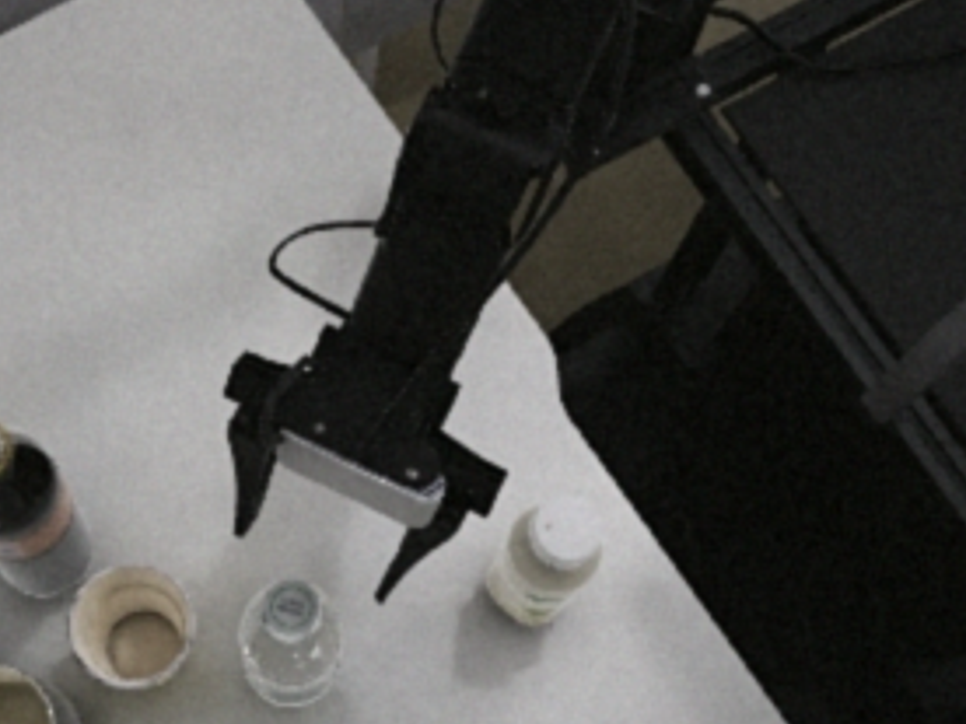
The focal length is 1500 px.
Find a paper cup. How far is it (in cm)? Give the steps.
Pixel: (127, 610)
Endpoints: (67, 624), (195, 624)
Size in pixels = 195 - 67 = 128 px
Real size ≈ 7.5 cm
Distance from the camera = focal length * real size / size in pixels = 1500 * 7.5 / 128 = 87.9 cm
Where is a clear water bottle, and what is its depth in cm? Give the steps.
Pixel: (278, 666)
Endpoints: (242, 645), (342, 645)
Size in pixels = 342 - 242 = 100 px
Real size ≈ 5.6 cm
Distance from the camera = focal length * real size / size in pixels = 1500 * 5.6 / 100 = 84.0 cm
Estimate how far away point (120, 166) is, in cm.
105.8
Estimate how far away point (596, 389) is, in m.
1.617
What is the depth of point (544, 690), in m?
0.962
